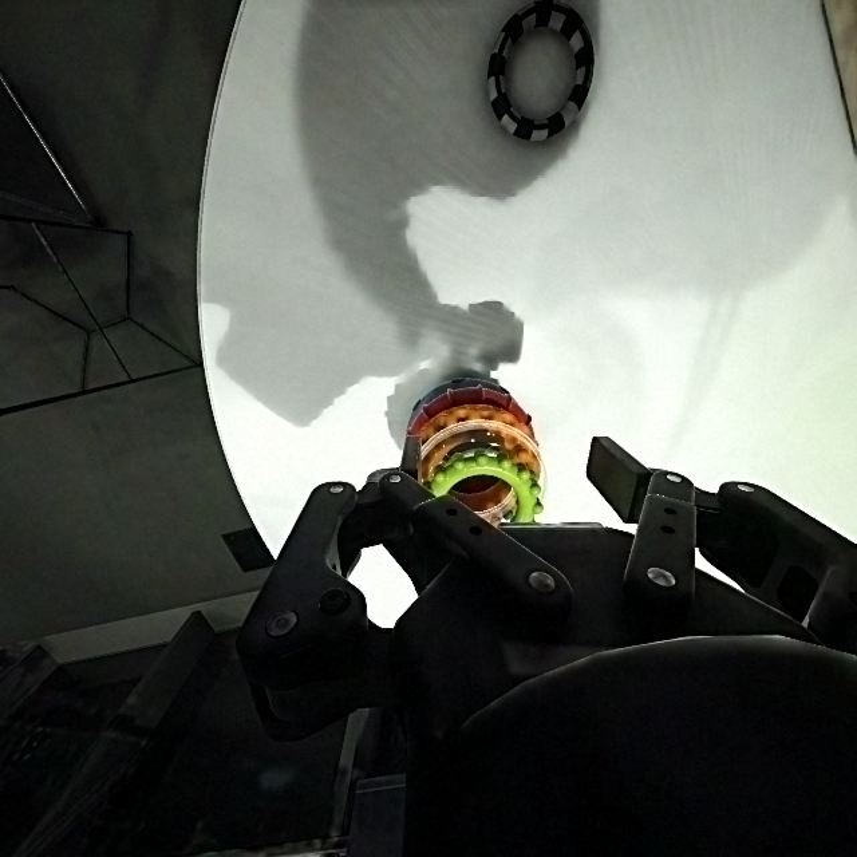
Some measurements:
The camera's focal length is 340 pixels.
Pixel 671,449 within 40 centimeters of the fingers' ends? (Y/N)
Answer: Y
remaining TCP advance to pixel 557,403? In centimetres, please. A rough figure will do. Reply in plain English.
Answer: Around 11 centimeters to go.
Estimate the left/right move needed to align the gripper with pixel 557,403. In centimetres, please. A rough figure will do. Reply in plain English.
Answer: 7 centimeters to the right.
